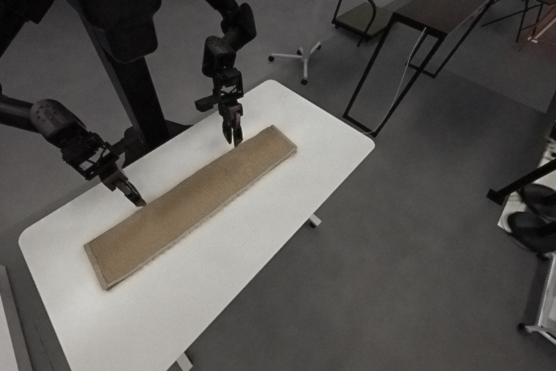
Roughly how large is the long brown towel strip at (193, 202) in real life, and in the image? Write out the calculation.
Actual size ≈ 79.1 cm
Opposite edges: (93, 269), (288, 139)
Size in pixels = √((288 − 93)² + (269 − 139)²) = 234 px
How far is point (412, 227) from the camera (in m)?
1.658
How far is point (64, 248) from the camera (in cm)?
76.1
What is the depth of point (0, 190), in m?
1.729
